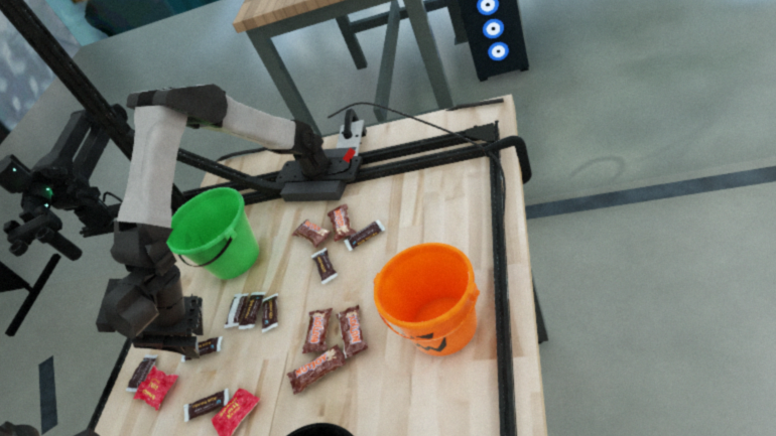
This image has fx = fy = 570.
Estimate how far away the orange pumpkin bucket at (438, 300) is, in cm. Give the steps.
True span ~ 17.2 cm
Opposite edges: (412, 245), (443, 355)
Apparent span = sqrt((443 - 412)**2 + (355 - 245)**2) = 114 px
Depth = focal length * true span / apparent span = 570 * 17.2 / 114 = 86.0 cm
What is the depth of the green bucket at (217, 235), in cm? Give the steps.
True span ~ 18.2 cm
Opposite edges: (196, 195), (224, 279)
Apparent span = sqrt((224 - 196)**2 + (279 - 195)**2) = 89 px
Depth = focal length * true span / apparent span = 570 * 18.2 / 89 = 116.6 cm
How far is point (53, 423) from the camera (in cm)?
230.2
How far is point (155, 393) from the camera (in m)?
1.01
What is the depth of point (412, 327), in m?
0.79
